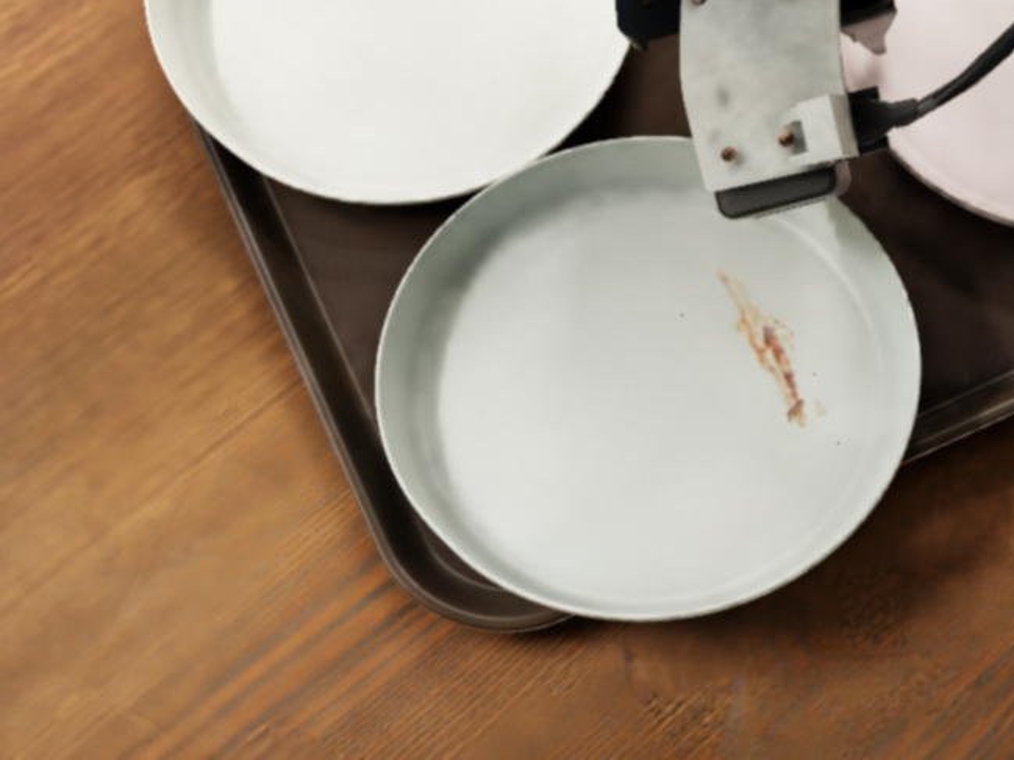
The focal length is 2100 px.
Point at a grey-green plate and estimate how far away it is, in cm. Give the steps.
Pixel: (775, 369)
Opposite edges: (400, 283), (888, 483)
Span in pixels = sqrt((888 - 400)^2 + (483 - 283)^2) = 527 px
Physical span ≈ 18.4 cm
Depth = focal length * physical span / span in pixels = 2100 * 18.4 / 527 = 73.3 cm
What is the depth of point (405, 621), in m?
0.71
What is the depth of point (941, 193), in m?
0.74
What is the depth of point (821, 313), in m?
0.74
